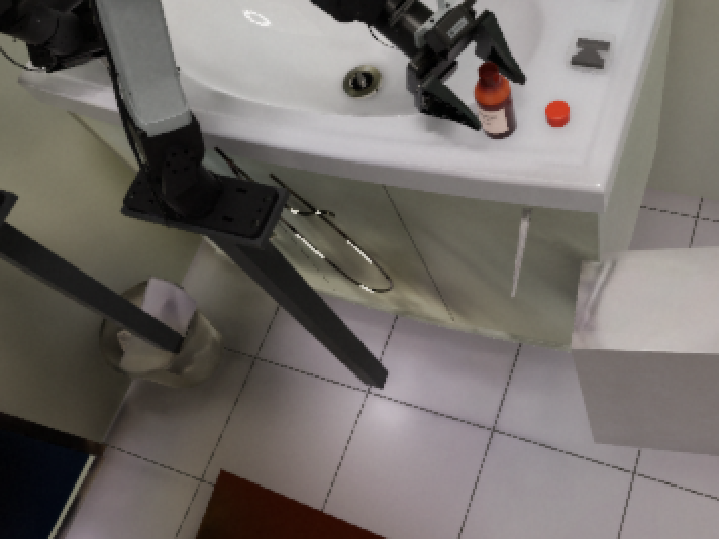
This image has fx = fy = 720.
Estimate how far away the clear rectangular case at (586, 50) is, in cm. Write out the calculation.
Real size ≈ 5.3 cm
Edges: (567, 48), (611, 54)
Apparent size = √((611 - 567)² + (54 - 48)²) = 44 px
Depth = focal length · real size / apparent size = 720 · 5.3 / 44 = 86.7 cm
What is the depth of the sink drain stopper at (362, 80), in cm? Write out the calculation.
Real size ≈ 6.3 cm
Edges: (347, 96), (375, 68)
Apparent size = √((375 - 347)² + (96 - 68)²) = 40 px
Depth = focal length · real size / apparent size = 720 · 6.3 / 40 = 113.4 cm
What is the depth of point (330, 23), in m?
1.156
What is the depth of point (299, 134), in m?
0.914
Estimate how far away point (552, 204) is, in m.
0.854
